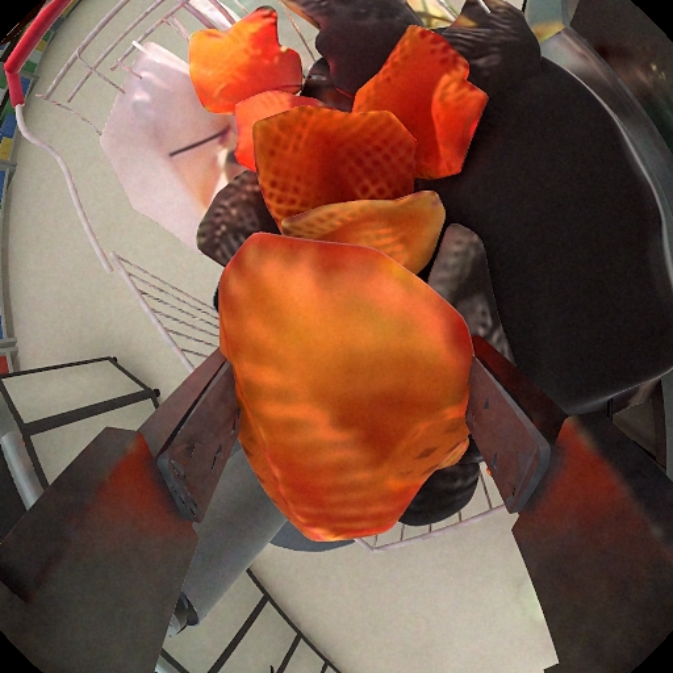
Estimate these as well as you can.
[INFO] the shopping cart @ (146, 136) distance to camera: 11.1 in
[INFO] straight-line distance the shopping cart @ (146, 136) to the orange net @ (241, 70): 6.5 in
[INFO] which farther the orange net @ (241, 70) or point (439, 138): the orange net @ (241, 70)
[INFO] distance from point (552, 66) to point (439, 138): 4.7 in
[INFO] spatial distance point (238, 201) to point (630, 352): 13.0 in
